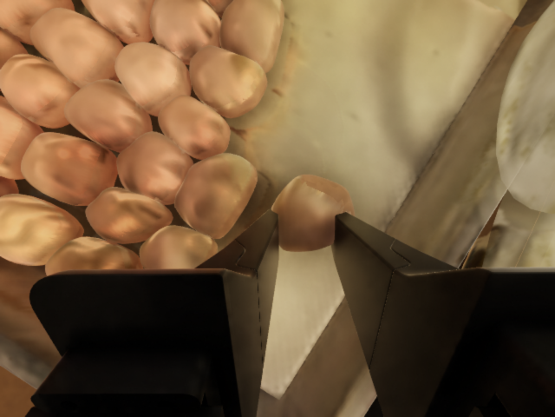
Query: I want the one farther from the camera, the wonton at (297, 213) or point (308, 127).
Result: point (308, 127)
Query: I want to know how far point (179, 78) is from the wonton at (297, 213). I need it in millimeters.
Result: roughly 79 mm
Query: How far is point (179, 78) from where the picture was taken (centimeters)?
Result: roughly 11.3 cm
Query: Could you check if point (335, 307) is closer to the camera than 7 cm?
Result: nope
